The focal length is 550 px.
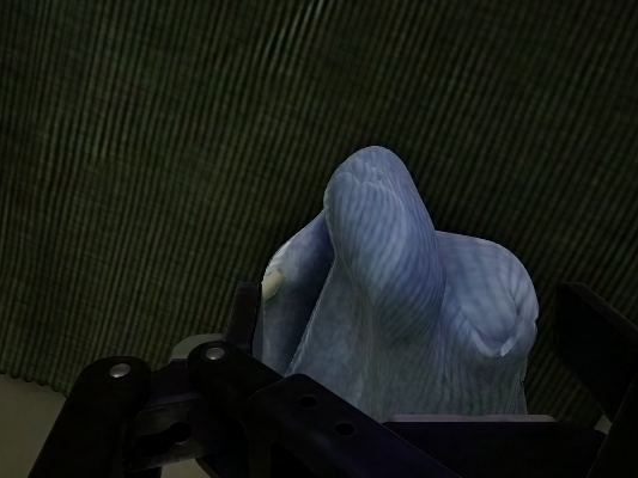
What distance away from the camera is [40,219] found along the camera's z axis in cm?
20.2

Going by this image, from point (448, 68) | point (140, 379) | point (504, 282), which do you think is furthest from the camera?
point (448, 68)

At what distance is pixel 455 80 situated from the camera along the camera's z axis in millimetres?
169

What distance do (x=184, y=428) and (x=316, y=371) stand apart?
0.233 feet

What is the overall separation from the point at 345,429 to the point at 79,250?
15.3cm

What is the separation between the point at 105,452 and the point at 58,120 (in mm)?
141

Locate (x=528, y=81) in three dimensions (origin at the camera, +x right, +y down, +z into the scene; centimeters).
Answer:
(6.3, -4.8, 16.7)

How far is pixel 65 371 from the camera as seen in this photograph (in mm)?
221

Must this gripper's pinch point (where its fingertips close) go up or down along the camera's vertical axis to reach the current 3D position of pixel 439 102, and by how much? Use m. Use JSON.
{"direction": "up", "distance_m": 0.060}

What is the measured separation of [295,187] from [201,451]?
96 mm

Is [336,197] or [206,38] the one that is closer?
[336,197]

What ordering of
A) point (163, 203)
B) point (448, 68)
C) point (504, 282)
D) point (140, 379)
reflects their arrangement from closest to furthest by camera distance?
point (140, 379) → point (504, 282) → point (448, 68) → point (163, 203)

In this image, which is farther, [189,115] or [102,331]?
[102,331]

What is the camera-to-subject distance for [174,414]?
0.356 ft

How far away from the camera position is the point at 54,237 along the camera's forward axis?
0.20m

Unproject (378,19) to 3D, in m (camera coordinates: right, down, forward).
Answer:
(0.018, -0.067, 0.167)

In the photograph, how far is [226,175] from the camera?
0.19 m

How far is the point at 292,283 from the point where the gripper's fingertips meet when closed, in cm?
3.5

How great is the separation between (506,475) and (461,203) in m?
0.11

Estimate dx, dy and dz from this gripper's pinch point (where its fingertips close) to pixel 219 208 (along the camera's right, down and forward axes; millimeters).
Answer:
(-61, -28, 17)

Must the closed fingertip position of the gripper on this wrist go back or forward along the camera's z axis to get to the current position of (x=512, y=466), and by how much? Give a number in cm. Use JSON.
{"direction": "back", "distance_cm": 8.7}

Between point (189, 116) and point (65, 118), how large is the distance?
4.6 cm

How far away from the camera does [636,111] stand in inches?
6.47

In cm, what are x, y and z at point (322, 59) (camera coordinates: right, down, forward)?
(0.1, -5.7, 17.3)

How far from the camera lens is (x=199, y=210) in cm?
19.2

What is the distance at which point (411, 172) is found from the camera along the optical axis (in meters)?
0.18

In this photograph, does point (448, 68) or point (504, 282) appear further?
point (448, 68)
